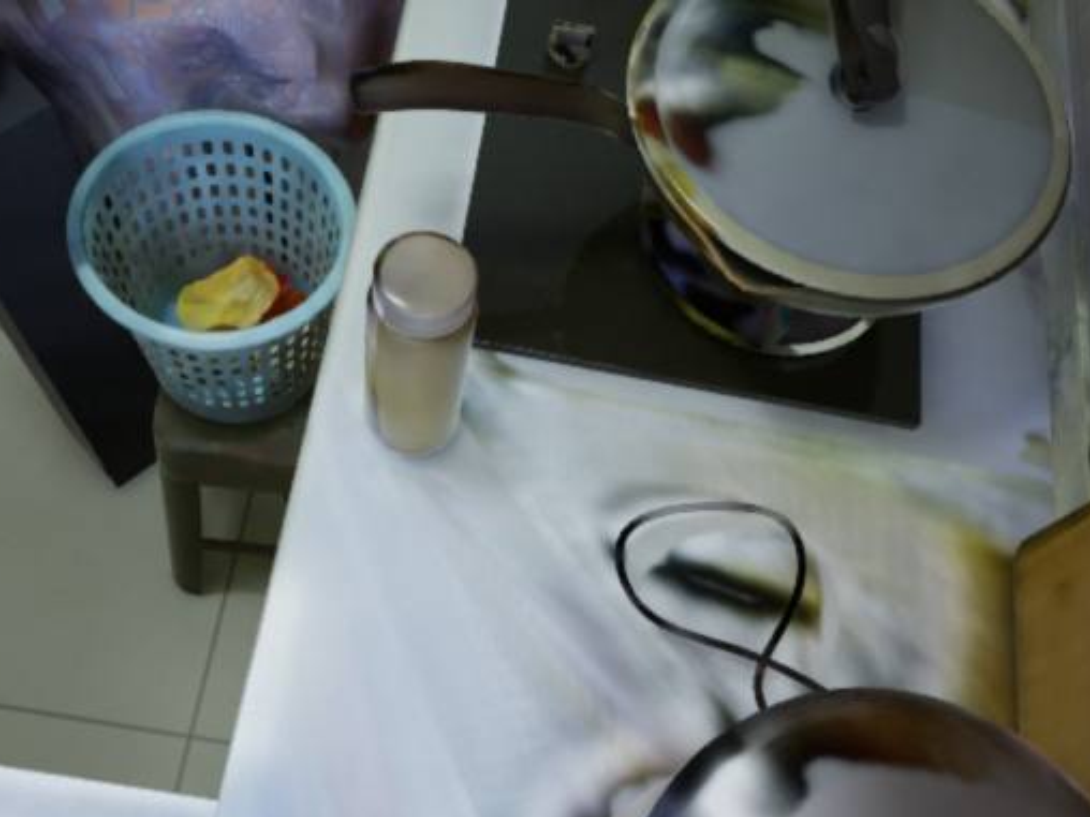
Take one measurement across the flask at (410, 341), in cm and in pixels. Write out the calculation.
Actual size ≈ 7.2 cm
Edge pixels: (364, 338), (471, 346)
Size in pixels = √((471 − 364)² + (346 − 338)²) = 107 px
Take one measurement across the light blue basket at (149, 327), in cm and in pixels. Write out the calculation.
Actual size ≈ 31.5 cm
Edge pixels: (168, 394), (236, 111)
Size in pixels = √((236 − 168)² + (394 − 111)²) = 291 px
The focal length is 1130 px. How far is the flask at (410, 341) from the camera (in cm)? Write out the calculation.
Distance from the camera = focal length × actual size / size in pixels = 1130 × 7.2 / 107 = 76.0 cm
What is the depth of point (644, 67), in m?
0.82
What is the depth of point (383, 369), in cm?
76.6
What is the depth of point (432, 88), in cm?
76.8
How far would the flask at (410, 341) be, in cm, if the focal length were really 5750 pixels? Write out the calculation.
Distance from the camera = focal length × actual size / size in pixels = 5750 × 7.2 / 107 = 386.9 cm
